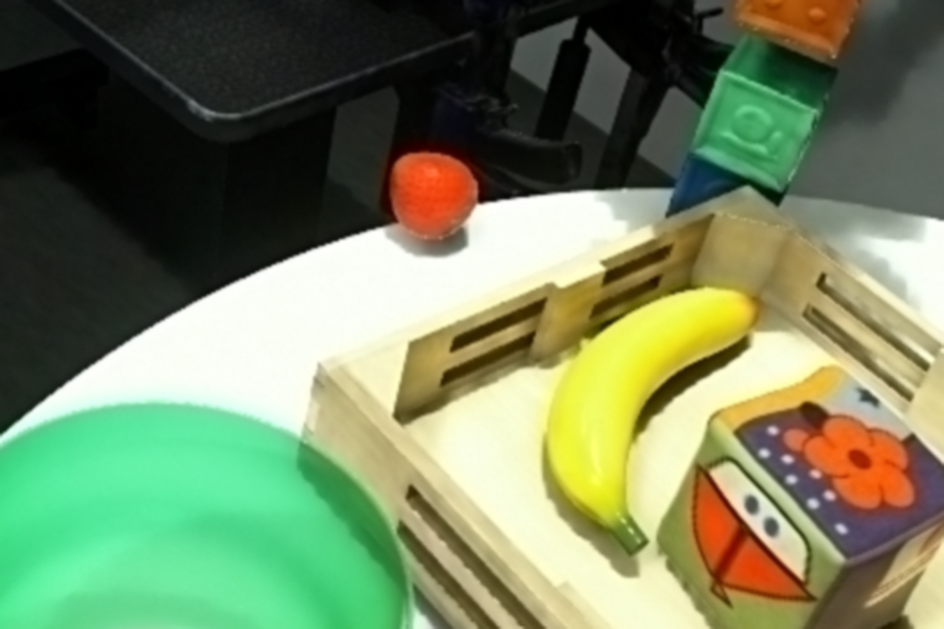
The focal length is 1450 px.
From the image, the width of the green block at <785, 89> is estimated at 5.5 cm.
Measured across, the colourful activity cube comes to 10.6 cm.
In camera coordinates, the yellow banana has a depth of 61.3 cm.
